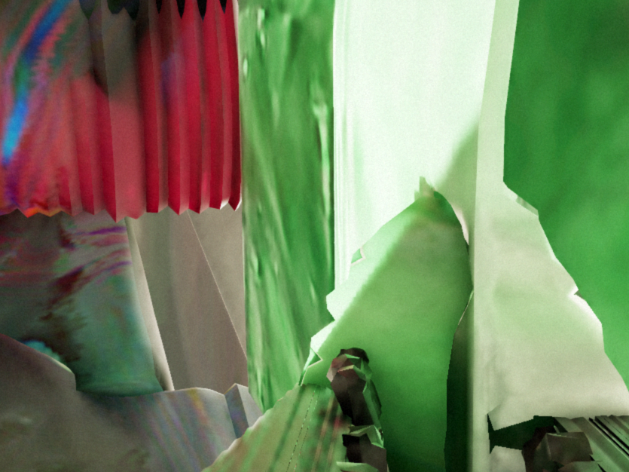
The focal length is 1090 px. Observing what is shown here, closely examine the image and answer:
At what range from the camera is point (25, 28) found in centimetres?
31.9

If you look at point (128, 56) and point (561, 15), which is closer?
point (561, 15)

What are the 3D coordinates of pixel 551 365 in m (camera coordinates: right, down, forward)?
(0.012, 0.007, 0.056)

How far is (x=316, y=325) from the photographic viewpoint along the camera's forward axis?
0.768 ft

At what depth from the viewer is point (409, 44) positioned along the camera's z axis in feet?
0.221

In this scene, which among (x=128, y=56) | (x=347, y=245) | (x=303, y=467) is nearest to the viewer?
(x=303, y=467)

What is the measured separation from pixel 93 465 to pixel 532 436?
29.6 centimetres

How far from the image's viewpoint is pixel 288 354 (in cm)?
25.8

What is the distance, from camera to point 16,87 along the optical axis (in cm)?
32.6

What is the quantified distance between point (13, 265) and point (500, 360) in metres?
0.389

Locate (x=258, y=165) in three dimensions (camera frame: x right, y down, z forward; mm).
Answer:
(-14, -17, 271)

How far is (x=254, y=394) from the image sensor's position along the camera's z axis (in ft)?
0.968

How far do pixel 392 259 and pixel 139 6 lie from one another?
28.8 centimetres

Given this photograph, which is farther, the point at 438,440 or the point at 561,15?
the point at 561,15

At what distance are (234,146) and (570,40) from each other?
0.221 m

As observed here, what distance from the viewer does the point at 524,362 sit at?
0.056 metres

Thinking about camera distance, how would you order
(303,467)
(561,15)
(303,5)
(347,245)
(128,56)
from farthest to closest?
(128,56) > (303,5) > (561,15) > (347,245) > (303,467)

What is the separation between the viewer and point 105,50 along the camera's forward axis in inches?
13.06

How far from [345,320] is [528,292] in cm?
1.3

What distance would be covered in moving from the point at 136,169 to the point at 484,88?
0.309m

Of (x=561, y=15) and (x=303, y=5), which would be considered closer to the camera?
(x=561, y=15)

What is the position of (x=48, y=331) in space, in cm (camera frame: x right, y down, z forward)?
(-9.3, 3.3, 38.4)

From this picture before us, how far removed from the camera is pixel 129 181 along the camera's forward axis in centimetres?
35.5
